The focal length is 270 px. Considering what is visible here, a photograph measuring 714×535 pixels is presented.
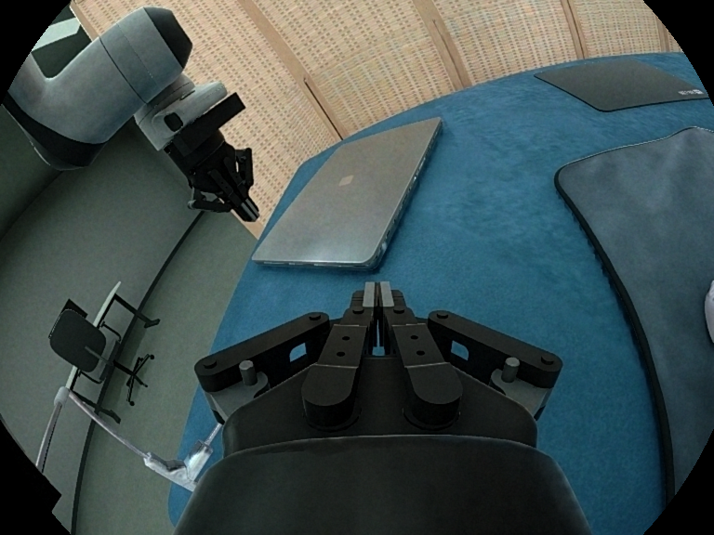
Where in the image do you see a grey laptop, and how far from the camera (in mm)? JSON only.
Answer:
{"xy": [374, 167], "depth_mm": 341}

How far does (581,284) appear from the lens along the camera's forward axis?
0.131 m

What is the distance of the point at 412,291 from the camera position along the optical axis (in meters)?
0.206

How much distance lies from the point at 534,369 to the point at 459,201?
0.665 ft

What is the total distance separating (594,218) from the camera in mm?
142

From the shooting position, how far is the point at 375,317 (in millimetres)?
123

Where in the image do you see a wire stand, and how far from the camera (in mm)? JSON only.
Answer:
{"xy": [186, 475], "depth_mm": 148}

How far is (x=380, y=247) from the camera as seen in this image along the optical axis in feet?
0.779

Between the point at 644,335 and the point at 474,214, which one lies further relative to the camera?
the point at 474,214

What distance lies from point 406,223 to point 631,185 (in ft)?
0.724

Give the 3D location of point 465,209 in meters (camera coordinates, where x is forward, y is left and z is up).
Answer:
(0.231, -0.100, 0.053)

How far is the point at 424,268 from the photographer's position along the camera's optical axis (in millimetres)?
213

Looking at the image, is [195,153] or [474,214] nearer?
[474,214]

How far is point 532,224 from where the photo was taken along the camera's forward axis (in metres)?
0.181

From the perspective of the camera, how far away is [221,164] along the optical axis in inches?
12.44

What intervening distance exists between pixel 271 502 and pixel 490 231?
0.222m

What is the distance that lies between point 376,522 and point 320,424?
0.142 feet

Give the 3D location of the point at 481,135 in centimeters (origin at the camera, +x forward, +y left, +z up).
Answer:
(29.9, -16.3, 17.4)

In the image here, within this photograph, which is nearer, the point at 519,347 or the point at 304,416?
the point at 304,416
